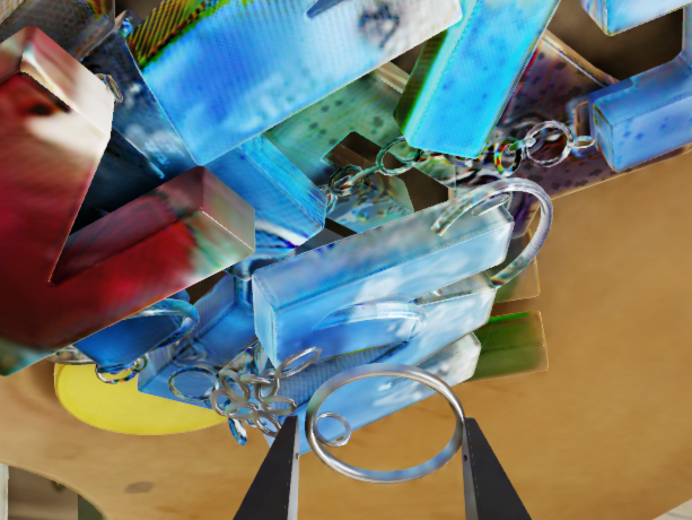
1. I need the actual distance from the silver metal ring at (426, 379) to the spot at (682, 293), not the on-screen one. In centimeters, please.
about 10.1 centimeters
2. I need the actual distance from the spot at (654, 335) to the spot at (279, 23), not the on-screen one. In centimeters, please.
about 15.1 centimeters
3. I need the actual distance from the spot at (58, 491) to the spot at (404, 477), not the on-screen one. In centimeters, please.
about 62.3 centimeters
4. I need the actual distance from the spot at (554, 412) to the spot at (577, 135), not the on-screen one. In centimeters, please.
about 11.7 centimeters
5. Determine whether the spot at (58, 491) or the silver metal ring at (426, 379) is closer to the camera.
the silver metal ring at (426, 379)
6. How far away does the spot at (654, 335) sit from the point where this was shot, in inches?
about 9.3 inches
